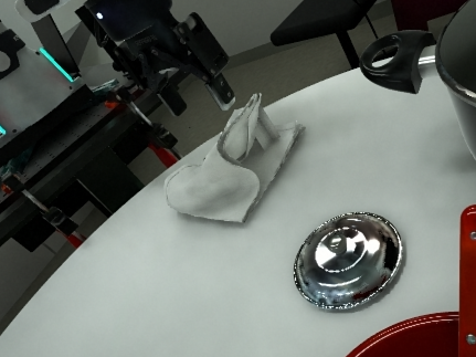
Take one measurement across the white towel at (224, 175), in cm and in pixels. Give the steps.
Physical size ≈ 15.5 cm
Edge pixels: (194, 215), (268, 117)
Size in the image = √((268 - 194)² + (215 - 117)²) = 123 px
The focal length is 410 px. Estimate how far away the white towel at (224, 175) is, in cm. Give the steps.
Distance from the camera = focal length · physical size / size in the image = 410 · 15.5 / 123 = 51.7 cm
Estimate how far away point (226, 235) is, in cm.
45.9
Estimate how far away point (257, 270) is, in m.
0.395
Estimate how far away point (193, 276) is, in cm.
43.4
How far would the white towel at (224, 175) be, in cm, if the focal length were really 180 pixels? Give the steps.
Distance from the camera = focal length · physical size / size in the image = 180 · 15.5 / 123 = 22.7 cm
